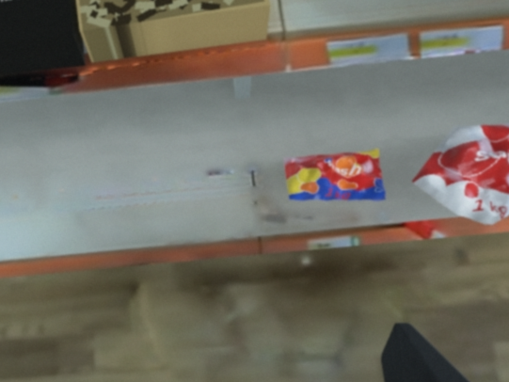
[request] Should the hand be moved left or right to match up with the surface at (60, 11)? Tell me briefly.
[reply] My answer: left.
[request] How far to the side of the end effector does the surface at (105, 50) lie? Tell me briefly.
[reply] Roughly 7.0 centimeters to the left.
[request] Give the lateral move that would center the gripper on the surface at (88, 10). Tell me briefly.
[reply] Close to 8.2 centimeters to the left.
